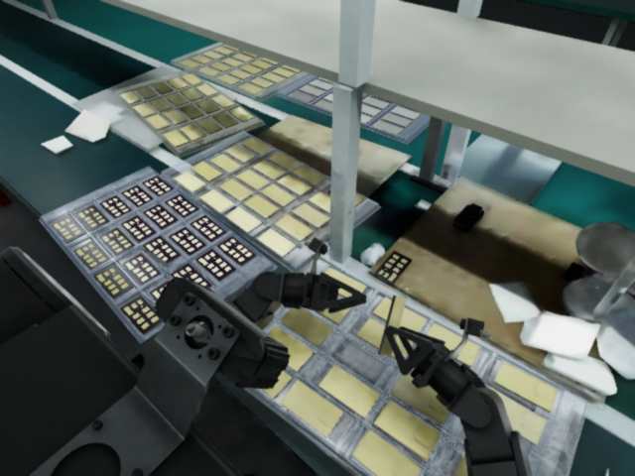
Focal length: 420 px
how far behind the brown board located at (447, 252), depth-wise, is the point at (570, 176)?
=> 246 millimetres
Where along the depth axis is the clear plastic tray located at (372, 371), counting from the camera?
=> 818 millimetres
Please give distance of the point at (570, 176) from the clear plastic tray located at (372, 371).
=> 988 millimetres
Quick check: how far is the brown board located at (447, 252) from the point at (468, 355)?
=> 332 millimetres
